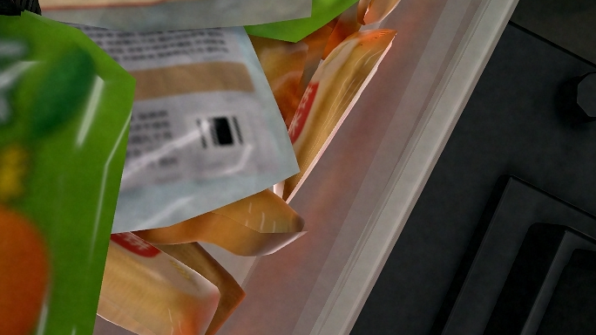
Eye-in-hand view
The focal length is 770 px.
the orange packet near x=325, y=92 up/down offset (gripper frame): Up by 1.8 inches.
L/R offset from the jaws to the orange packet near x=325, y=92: Right by 2.2 inches.
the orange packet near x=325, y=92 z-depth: 12.6 inches.
